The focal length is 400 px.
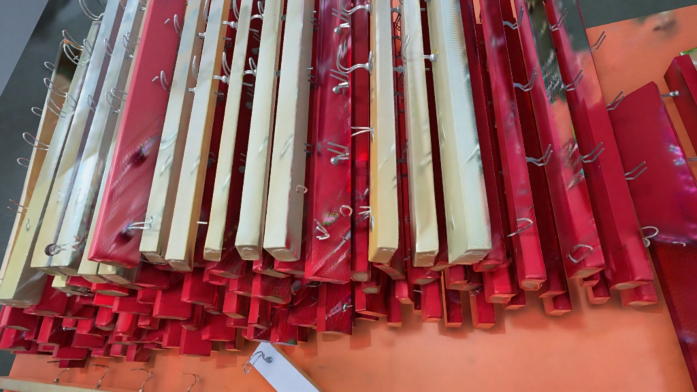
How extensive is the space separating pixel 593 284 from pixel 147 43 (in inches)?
19.32

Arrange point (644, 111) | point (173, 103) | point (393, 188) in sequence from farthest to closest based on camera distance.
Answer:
point (644, 111), point (173, 103), point (393, 188)

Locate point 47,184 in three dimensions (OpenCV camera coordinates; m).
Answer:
(-0.337, -0.013, 0.442)

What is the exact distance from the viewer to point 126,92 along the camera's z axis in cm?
43.6

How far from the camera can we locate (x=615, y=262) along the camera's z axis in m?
0.343

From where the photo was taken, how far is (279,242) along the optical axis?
0.950 feet

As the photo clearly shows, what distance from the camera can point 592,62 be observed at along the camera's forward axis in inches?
16.38

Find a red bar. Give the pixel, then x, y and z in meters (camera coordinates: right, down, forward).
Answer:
(506, 99), at (0.142, -0.087, 0.354)

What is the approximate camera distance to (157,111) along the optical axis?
1.286ft

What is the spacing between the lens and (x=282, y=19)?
1.430ft

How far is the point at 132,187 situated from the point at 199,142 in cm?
7.0

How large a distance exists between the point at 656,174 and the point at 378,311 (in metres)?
0.315

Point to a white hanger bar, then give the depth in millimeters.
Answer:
[271, 361], 488 millimeters

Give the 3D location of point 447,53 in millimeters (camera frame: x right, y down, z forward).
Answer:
(85, -123, 341)

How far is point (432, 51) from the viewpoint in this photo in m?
0.383

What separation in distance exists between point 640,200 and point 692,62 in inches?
6.35

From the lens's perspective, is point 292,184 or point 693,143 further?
point 693,143

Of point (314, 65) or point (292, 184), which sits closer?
point (292, 184)

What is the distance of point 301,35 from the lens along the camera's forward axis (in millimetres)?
385
